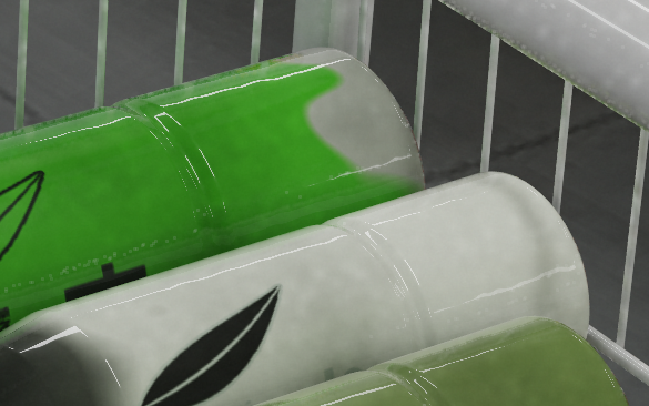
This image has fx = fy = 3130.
### What distance is the spot at (x=0, y=62) from the camera at?
A. 2.55 m
B. 1.12 m
C. 1.69 m
D. 3.85 m
C

### Who is nearer to the camera, the spot at (x=625, y=22) or the spot at (x=582, y=246)?
A. the spot at (x=625, y=22)
B. the spot at (x=582, y=246)
A

### How far does the spot at (x=584, y=219) lie from the point of view of this shot?
A. 3.30 m
B. 1.58 m
B

